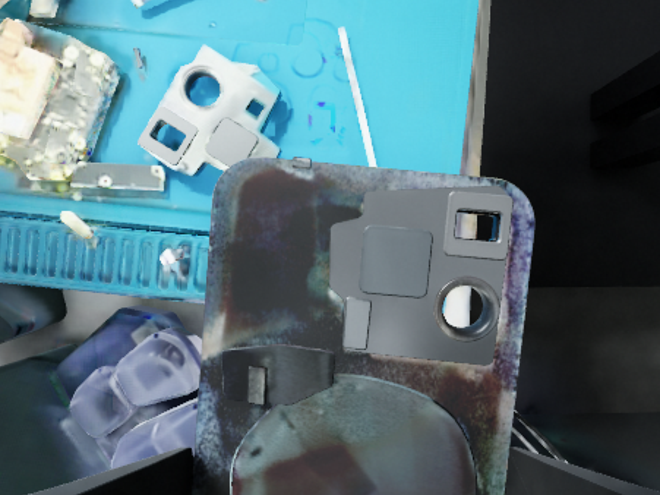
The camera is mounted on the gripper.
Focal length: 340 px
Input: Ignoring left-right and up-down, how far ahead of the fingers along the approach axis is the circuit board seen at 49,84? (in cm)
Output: The remaining forward travel before the fingers are even with the circuit board seen at 49,84 is 3.4 cm.
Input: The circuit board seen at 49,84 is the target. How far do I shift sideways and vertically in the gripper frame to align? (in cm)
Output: In the end effector's frame, pointing the fingers straight at the circuit board seen at 49,84 calls for a shift of 10.0 cm left and 10.9 cm up.
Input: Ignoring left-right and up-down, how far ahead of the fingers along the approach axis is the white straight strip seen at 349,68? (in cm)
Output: The remaining forward travel before the fingers are even with the white straight strip seen at 349,68 is 4.0 cm.
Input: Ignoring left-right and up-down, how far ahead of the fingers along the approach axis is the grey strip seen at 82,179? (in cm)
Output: The remaining forward travel before the fingers are even with the grey strip seen at 82,179 is 3.6 cm.
